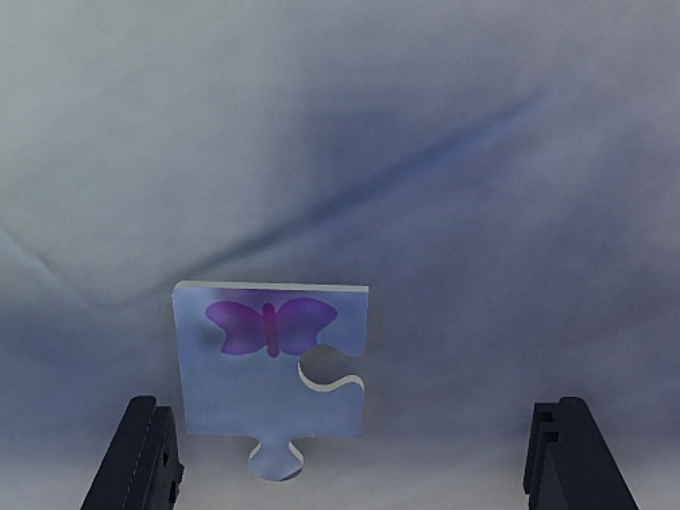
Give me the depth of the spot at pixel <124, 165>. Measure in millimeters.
approx. 111 millimeters

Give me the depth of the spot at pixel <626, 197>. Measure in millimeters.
approx. 112 millimeters

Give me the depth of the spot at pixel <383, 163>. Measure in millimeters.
approx. 110 millimeters

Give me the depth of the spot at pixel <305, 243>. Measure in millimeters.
approx. 117 millimeters

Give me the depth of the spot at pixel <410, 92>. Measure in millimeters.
approx. 105 millimeters

